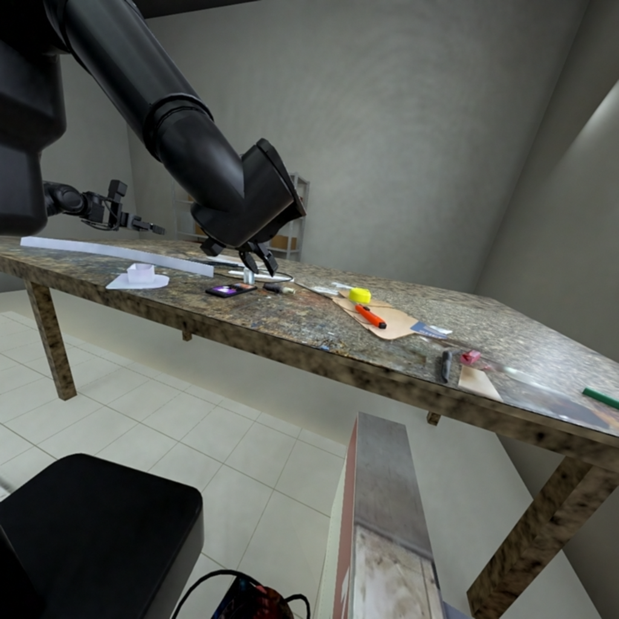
### Let me know the depth of the black smartphone near (x=228, y=289).
1. 33 cm 2. 71 cm 3. 154 cm
2

### How long would a straight line from the long white strip near (x=182, y=265) to the flat cream offcut near (x=467, y=382) be?
1. 51 cm 2. 101 cm
2

### Depth reading at the brown cutouts near (x=405, y=323)?
1. 42 cm 2. 65 cm
2

